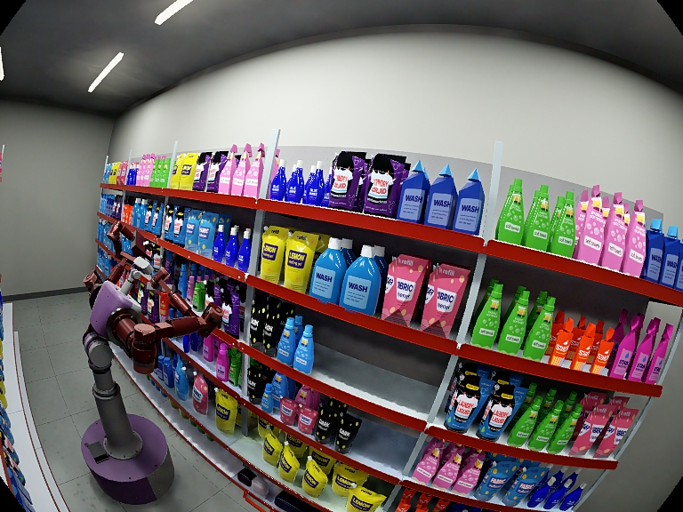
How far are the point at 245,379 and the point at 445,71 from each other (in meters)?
1.82

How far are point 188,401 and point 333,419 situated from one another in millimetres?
1078

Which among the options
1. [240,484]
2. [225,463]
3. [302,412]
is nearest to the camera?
[302,412]

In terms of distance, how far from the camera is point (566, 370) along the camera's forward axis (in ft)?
2.08

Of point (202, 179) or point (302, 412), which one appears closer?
point (302, 412)

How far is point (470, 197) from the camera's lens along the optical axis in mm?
777

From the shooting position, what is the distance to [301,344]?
3.519ft

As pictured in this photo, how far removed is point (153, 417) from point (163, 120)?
2.70 meters

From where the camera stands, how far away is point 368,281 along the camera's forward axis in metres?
0.93

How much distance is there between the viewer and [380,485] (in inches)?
44.70

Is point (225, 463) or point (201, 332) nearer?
point (201, 332)

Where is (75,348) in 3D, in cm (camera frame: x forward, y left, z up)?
(188.4, 281.8, -98.3)

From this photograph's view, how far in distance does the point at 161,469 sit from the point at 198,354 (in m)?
0.78

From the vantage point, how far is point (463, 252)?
1068 mm

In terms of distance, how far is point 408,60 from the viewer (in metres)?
1.15

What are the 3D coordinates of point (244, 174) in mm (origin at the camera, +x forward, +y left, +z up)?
(1175, 439, 367)

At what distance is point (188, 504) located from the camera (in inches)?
39.05
